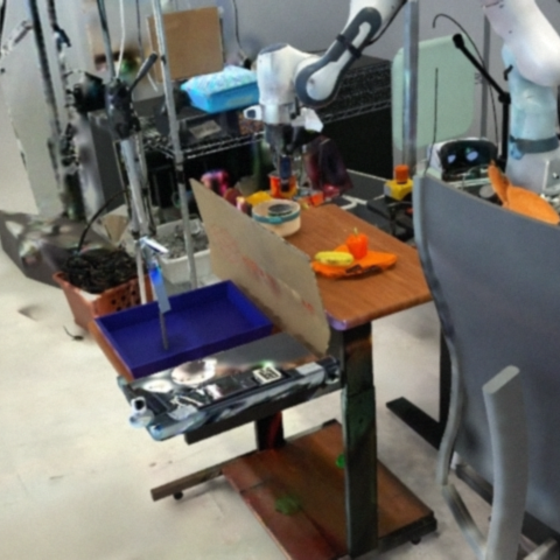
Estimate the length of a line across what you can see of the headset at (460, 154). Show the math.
Actual span ≈ 18.3 cm
Edges: (430, 161), (496, 148)
Span in the image = √((496 - 430)² + (161 - 148)²) = 67 px
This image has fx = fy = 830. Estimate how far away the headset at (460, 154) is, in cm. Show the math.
Depth = focal length · actual span / span in the image = 830 · 18.3 / 67 = 226.7 cm
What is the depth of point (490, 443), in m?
1.597
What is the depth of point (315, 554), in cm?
208.2
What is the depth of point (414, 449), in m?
2.519
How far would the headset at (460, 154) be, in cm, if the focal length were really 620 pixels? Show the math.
Depth = focal length · actual span / span in the image = 620 · 18.3 / 67 = 169.3 cm
